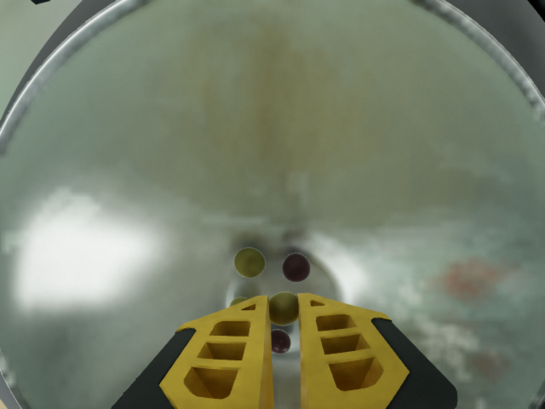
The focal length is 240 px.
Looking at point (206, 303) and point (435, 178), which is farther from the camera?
point (206, 303)

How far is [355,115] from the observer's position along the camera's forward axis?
7.5cm

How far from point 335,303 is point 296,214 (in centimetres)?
4.9

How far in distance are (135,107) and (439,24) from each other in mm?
86

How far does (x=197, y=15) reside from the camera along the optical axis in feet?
0.142

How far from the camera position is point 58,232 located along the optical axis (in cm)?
6.5

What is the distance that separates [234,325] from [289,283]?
5.7 cm

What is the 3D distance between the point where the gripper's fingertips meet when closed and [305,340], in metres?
0.037

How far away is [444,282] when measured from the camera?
0.087m

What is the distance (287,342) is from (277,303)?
0.041 metres

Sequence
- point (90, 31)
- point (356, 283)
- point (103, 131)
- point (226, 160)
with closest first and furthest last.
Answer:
point (90, 31) → point (103, 131) → point (226, 160) → point (356, 283)

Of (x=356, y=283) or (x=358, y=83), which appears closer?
(x=358, y=83)

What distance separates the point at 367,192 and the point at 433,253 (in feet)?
0.138

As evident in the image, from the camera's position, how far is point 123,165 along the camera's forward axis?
7.5 cm

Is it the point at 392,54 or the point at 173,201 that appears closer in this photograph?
the point at 392,54

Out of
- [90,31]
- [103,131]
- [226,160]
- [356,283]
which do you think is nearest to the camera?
[90,31]

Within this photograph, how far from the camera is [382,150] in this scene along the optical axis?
82 millimetres

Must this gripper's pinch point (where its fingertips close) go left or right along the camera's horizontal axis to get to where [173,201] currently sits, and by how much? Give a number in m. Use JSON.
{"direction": "left", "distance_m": 0.047}

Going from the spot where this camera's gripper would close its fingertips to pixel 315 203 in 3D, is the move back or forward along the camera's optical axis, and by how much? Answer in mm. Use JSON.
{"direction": "forward", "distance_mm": 18}

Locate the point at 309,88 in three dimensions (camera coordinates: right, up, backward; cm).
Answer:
(1.2, 3.7, -7.0)

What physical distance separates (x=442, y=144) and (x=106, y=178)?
0.120m

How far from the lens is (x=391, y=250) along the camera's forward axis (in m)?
0.103

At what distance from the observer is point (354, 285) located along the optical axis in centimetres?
11.6

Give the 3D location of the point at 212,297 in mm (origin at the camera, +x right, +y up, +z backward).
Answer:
(-32, -50, -119)

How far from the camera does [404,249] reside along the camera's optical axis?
0.325ft

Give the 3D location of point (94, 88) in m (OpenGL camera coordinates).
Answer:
(-0.049, 0.032, -0.048)

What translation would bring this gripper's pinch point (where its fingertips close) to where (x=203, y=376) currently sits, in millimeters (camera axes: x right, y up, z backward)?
(-20, -2, 45)
